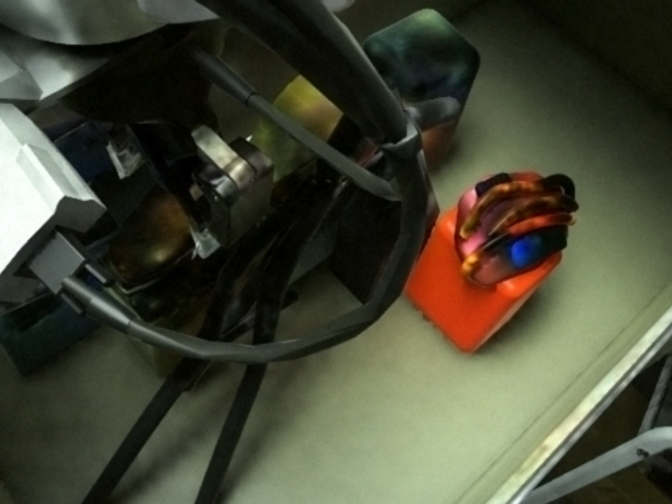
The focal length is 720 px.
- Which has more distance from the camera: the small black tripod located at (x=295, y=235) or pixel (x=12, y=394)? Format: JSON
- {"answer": "pixel (x=12, y=394)"}
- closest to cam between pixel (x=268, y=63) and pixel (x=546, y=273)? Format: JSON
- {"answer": "pixel (x=546, y=273)"}
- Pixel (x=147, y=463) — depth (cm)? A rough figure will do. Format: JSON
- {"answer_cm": 47}
